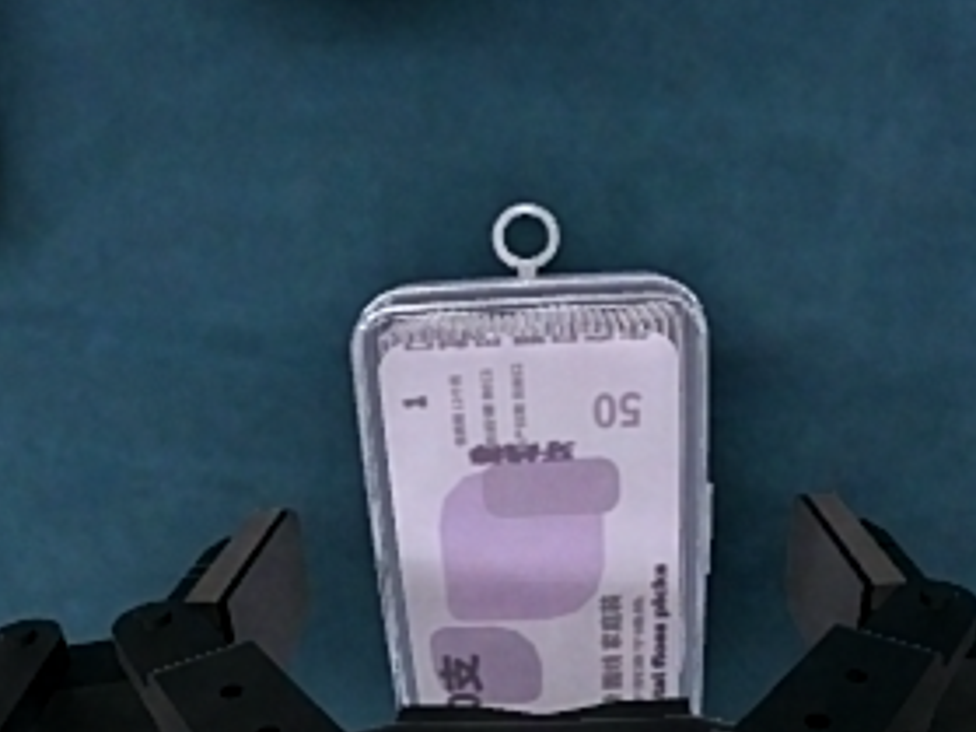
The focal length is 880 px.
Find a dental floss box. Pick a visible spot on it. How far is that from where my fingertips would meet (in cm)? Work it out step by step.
Where the fingertips would meet: at (545, 540), depth ≈ 15.6 cm
Dental floss box: at (505, 481), depth ≈ 14.7 cm
Forward = object depth - fingertip depth = 14.7 - 15.6 = -0.9 cm
Right of the fingertips ≈ -0.7 cm
Down from the fingertips ≈ -1.1 cm
Total distance = √(forward² + right² + down²) = √((-0.9)² + (-0.7)² + (-1.1)²) = 1.6 cm
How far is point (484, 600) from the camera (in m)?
0.154
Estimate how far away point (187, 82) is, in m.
0.148
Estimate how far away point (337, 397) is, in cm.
16.8
